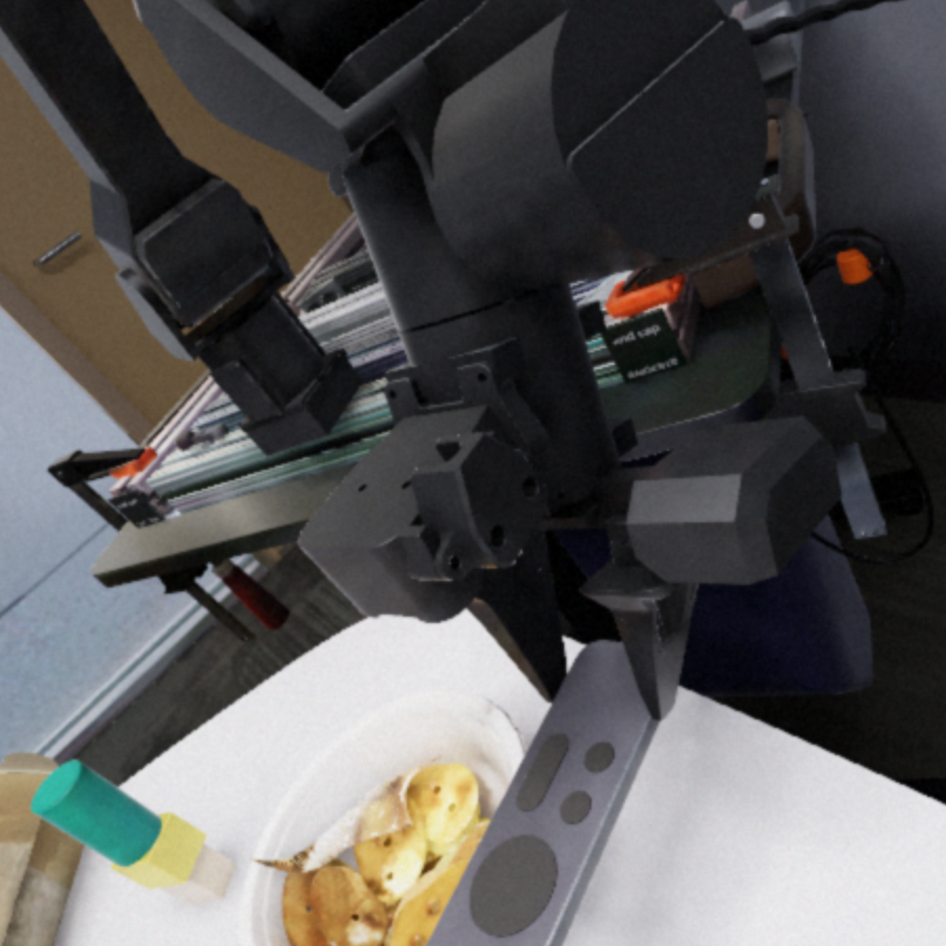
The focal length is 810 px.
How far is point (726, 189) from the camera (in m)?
0.18
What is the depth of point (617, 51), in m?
0.16
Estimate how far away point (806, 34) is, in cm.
124.0
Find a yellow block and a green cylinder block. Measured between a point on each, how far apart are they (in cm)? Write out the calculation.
Yellow block: pixel (177, 846), depth: about 45.2 cm
Green cylinder block: pixel (87, 802), depth: about 41.4 cm
Difference in the image plane: about 4.7 cm
Depth difference = 45.2 - 41.4 = 3.8 cm
Straight-line distance = sqrt(difference in the image plane^2 + depth difference^2) = sqrt(4.7^2 + 3.8^2) = 6.0 cm
